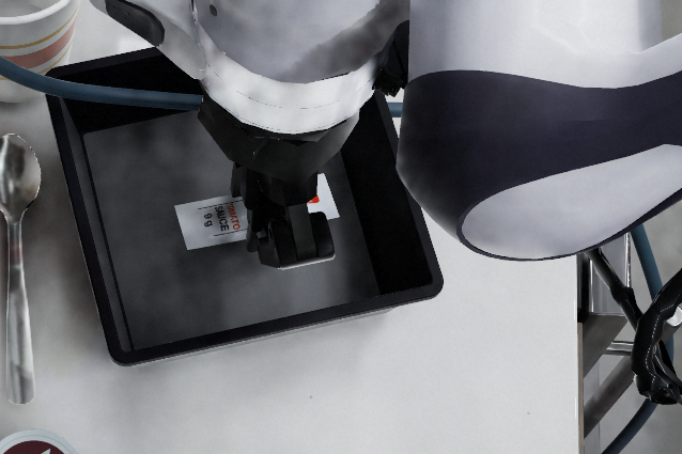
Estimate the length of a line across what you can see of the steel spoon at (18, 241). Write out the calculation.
Actual size: about 14.3 cm
Edge pixels: (7, 133), (35, 390)
Apparent size = sqrt((35 - 7)^2 + (390 - 133)^2) = 259 px
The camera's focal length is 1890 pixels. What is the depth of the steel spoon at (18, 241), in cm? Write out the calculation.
Distance = focal length * actual size / apparent size = 1890 * 14.3 / 259 = 104.4 cm
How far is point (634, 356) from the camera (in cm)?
68.9
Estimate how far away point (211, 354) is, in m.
0.989
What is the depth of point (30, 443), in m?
0.917
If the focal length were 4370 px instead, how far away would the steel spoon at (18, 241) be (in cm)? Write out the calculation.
Distance = focal length * actual size / apparent size = 4370 * 14.3 / 259 = 241.3 cm
